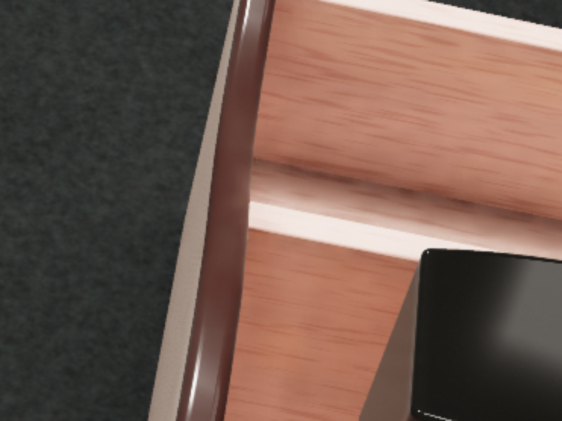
<question>distance camera point (x=268, y=118)
Measure in centimeters. Number only.</question>
<answer>39.8</answer>
<question>distance camera point (x=382, y=267)
Measure in centimeters. Number only.</question>
<answer>33.0</answer>
<question>distance camera point (x=41, y=97)
Measure in centimeters. Number only.</question>
<answer>46.6</answer>
<question>distance camera point (x=502, y=211)
Measure in centimeters. Number only.</question>
<answer>41.0</answer>
